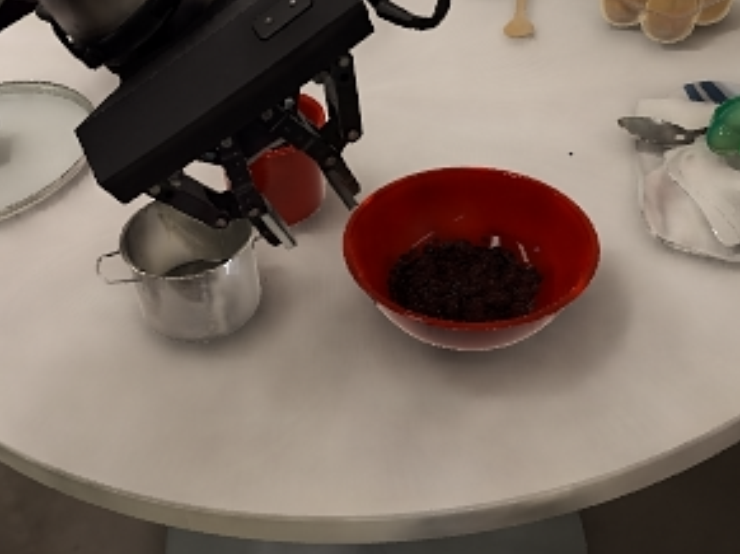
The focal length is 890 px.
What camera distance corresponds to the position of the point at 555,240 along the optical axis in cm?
64.1

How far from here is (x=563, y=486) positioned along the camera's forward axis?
536 millimetres

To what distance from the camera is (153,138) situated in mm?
353

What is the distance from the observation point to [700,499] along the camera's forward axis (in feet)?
4.63

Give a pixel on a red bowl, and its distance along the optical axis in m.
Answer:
(420,199), 0.666 m

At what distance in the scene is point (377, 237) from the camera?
649 mm

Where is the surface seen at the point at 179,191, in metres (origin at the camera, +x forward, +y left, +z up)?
(0.475, 0.104, 0.046)

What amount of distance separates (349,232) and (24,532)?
1019 millimetres

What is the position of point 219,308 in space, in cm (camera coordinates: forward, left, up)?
(60.6, 10.4, -2.2)

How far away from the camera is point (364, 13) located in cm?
35.1

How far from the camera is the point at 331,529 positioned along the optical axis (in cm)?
52.8

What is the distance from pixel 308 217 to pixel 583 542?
821 mm

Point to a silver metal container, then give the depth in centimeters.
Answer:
(212, 293), 59.4 centimeters

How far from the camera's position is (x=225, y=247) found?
67.4 centimetres
